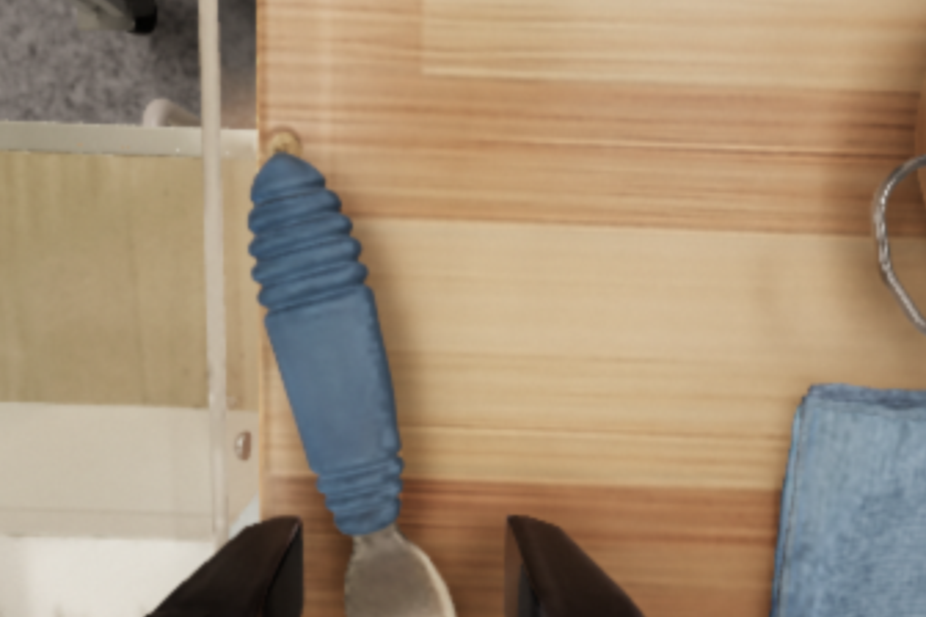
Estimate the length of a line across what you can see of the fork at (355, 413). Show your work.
True span ≈ 2.1 cm
Edge pixels: (297, 428), (396, 403)
Span in the image = √((396 - 297)² + (428 - 403)²) = 102 px
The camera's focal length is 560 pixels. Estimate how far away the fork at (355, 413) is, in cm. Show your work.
Distance = focal length × true span / span in the image = 560 × 2.1 / 102 = 11.5 cm
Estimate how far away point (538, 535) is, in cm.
11.2
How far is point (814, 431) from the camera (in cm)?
12.7
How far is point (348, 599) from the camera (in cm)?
13.2
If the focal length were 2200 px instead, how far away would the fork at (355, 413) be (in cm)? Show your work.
Distance = focal length × true span / span in the image = 2200 × 2.1 / 102 = 45.3 cm
